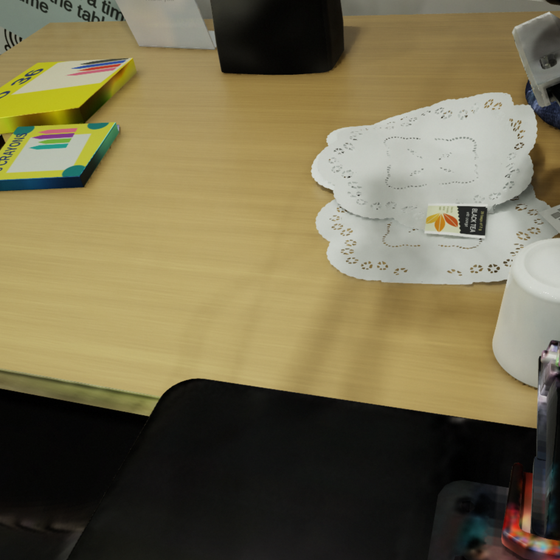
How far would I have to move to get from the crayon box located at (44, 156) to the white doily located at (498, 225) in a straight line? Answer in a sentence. The Euclidean distance from the crayon box located at (44, 156) to the white doily located at (498, 225) measures 601 millimeters.
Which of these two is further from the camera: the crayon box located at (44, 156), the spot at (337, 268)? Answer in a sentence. Comparing the spot at (337, 268) and the crayon box located at (44, 156), the more distant object is the crayon box located at (44, 156).
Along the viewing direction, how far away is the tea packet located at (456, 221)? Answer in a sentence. The tea packet located at (456, 221) appears at a camera distance of 713 millimeters.
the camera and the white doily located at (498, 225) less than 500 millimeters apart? no
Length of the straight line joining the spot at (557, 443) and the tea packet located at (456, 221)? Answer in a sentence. Measured in 3D, the distance from the spot at (557, 443) to the tea packet located at (456, 221) is 459 millimeters.
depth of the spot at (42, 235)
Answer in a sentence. The spot at (42, 235) is at a depth of 821 millimeters.
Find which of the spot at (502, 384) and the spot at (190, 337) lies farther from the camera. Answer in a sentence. Out of the spot at (502, 384) and the spot at (190, 337), the one further from the camera is the spot at (190, 337).
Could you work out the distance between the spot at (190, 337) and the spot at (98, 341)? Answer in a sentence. Between the spot at (190, 337) and the spot at (98, 341), the distance is 90 millimeters.
